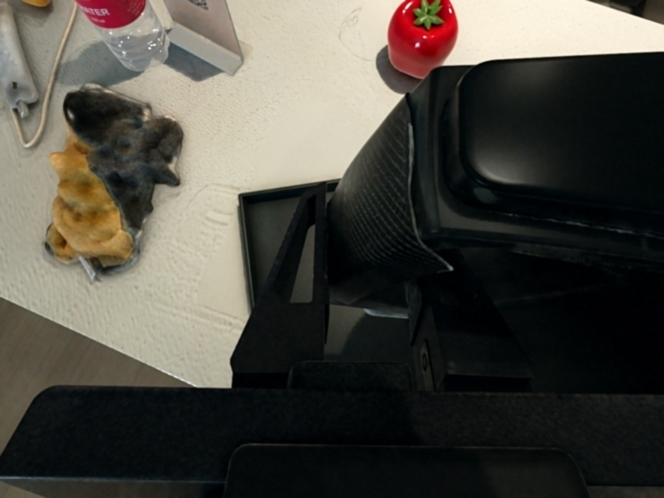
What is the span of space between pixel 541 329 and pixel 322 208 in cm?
6.9

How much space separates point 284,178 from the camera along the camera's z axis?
0.391 meters

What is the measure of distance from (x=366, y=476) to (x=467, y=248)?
0.104 m

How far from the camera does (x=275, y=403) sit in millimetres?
51

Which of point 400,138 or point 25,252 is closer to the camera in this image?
point 400,138

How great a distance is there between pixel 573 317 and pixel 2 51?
0.586m

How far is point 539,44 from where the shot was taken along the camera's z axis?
43.8 cm

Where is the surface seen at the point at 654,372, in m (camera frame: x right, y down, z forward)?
(0.064, 0.025, 0.071)

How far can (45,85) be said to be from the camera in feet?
1.368

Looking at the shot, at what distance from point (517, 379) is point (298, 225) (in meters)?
0.063

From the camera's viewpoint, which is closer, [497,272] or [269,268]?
[497,272]

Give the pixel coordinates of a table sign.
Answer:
(215, 43)

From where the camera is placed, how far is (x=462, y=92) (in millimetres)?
48

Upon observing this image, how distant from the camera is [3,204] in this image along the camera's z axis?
0.381m

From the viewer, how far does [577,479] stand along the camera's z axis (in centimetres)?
3.7

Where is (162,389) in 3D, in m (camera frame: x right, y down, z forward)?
(-0.025, 0.020, 0.053)

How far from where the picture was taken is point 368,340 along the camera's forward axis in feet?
1.135

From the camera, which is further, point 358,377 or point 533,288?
point 533,288
